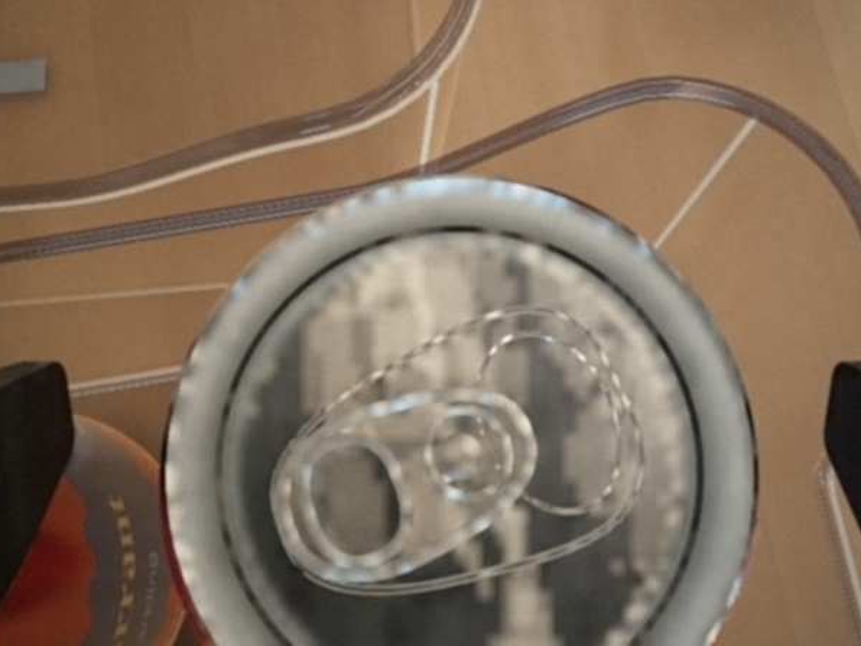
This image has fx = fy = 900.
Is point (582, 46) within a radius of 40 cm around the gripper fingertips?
Yes

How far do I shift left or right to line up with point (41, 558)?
Left by 5.4 cm

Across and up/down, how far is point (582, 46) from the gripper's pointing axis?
Right by 3.4 cm, then up by 3.0 cm

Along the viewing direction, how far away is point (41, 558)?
Approximately 11.9 cm

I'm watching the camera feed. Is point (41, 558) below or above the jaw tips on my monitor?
Below

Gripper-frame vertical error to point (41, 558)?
Down by 2.8 cm

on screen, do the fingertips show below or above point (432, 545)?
Above

